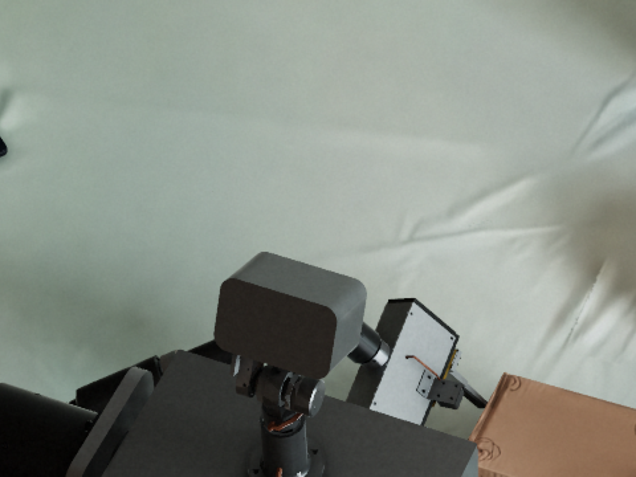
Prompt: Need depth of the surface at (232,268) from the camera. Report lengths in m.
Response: It's roughly 3.57 meters from the lens.

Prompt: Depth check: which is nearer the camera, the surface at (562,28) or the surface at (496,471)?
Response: Pretty sure it's the surface at (496,471).

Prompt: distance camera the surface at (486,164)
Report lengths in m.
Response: Approximately 3.67 meters.

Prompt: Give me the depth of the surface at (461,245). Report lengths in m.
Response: Close to 3.58 meters.

